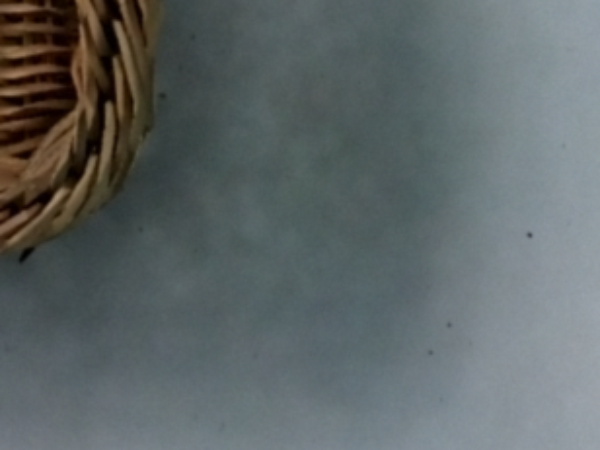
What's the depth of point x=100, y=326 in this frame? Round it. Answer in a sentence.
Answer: The z-distance from the camera to point x=100, y=326 is 42 cm.
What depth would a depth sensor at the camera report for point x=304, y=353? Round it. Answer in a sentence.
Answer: The camera depth at point x=304, y=353 is 41 cm.
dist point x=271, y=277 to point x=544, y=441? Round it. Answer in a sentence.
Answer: Measured point to point, point x=271, y=277 and point x=544, y=441 are 8 cm apart.
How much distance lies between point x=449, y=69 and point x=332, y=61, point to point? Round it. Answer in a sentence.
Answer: The distance from point x=449, y=69 to point x=332, y=61 is 3 cm.
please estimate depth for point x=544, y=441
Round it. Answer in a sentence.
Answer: The image puts point x=544, y=441 at a depth of 40 cm.
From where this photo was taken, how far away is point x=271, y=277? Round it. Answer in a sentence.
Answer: Point x=271, y=277 is at a depth of 42 cm.
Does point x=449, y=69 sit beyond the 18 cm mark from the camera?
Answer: Yes.
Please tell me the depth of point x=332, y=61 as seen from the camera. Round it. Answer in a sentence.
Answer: Along the camera's viewing axis, point x=332, y=61 is 42 cm out.
